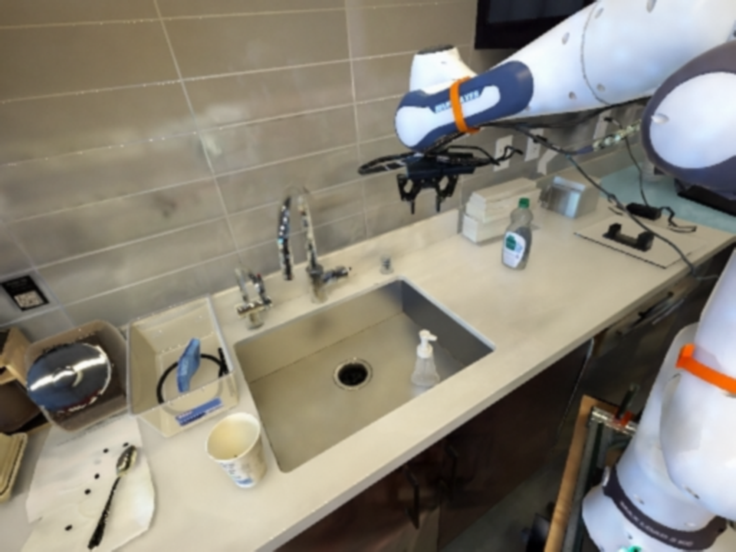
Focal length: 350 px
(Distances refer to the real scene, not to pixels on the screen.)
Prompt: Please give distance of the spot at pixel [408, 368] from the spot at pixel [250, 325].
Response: 47.1 cm

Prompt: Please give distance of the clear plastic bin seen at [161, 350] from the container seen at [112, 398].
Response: 22.0 cm

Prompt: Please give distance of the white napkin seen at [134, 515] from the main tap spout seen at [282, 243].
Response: 54.5 cm

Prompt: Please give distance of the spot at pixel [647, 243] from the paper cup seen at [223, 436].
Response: 130.8 cm

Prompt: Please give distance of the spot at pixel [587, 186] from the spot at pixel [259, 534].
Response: 144.8 cm

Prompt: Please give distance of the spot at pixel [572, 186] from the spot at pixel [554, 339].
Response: 76.8 cm

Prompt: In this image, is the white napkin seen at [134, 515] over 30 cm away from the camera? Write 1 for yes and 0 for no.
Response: 1

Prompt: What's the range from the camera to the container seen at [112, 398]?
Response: 72.2 cm

